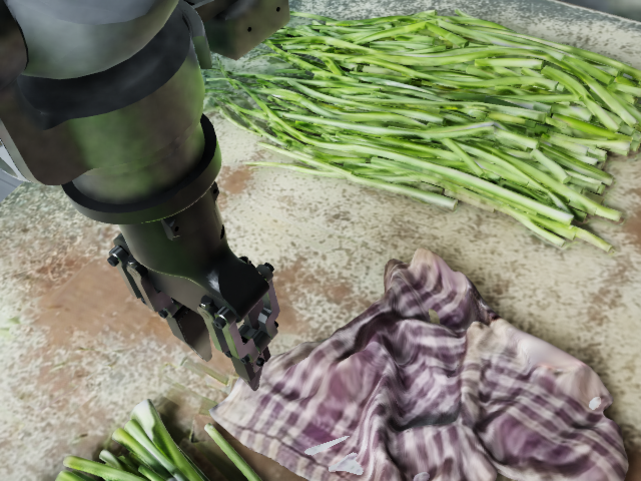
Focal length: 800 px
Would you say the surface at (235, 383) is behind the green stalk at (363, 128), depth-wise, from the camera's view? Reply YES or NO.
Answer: NO.
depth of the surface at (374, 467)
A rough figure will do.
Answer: ~48 cm.
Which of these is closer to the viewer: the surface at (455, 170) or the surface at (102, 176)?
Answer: The surface at (102, 176).
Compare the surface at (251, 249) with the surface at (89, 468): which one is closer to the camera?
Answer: The surface at (89, 468).
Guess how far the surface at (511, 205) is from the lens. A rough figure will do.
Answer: ~60 cm.
